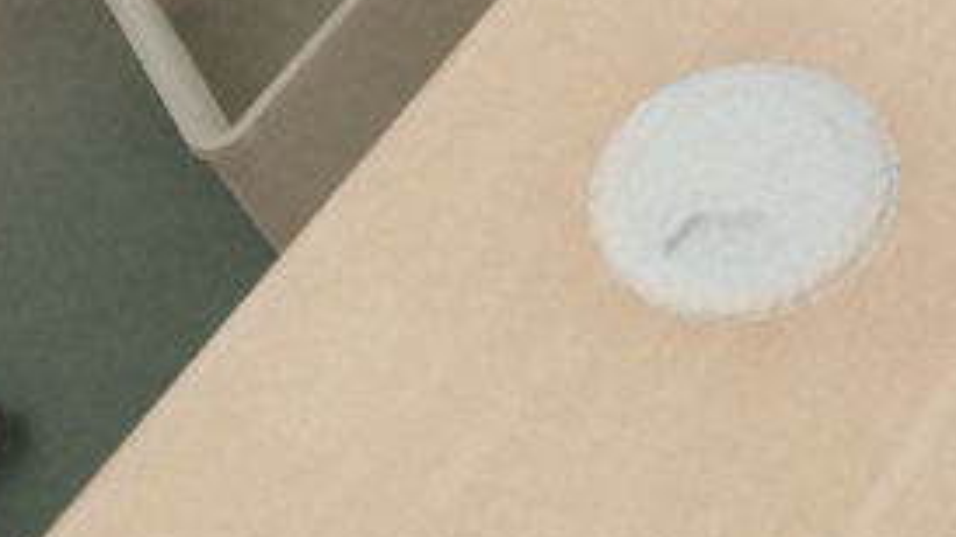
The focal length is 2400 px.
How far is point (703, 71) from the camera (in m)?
0.605
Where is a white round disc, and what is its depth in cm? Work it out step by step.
Position in the image: (737, 221)
Edges: (590, 191), (899, 191)
Apparent size = 899 − 590 = 309 px
Actual size ≈ 7.5 cm
Distance from the camera = focal length × actual size / apparent size = 2400 × 7.5 / 309 = 58.3 cm
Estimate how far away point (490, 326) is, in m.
0.572
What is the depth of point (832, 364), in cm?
54.4
